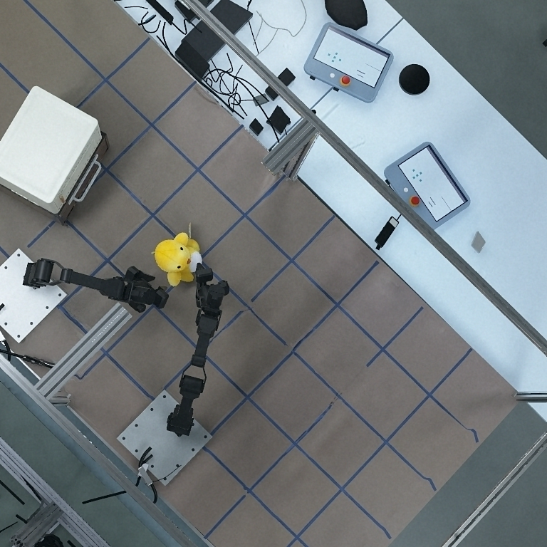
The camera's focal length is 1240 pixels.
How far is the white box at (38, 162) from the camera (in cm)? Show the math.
Physical size ≈ 37.1 cm
Opposite edges: (19, 195), (71, 105)
Size in the image = √((71 - 19)² + (195 - 105)²) = 104 px
Distance = focal length · physical size / size in the image = 1240 · 37.1 / 104 = 442.3 cm
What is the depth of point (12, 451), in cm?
473.3
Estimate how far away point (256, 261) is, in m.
4.615
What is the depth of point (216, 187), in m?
4.630
